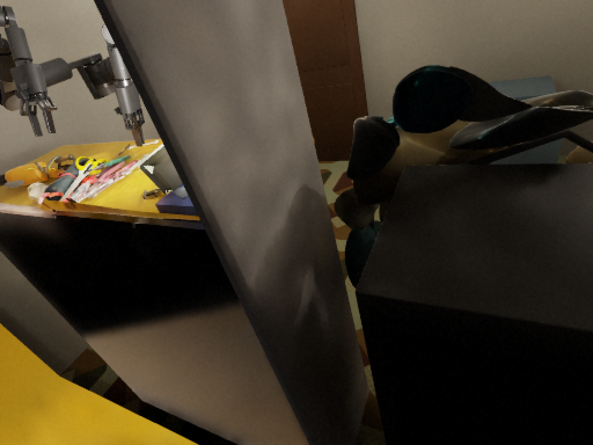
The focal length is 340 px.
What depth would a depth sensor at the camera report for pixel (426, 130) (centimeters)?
88.4 cm

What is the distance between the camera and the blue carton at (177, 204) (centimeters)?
71.8 cm

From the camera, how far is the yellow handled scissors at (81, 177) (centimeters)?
106.8 cm

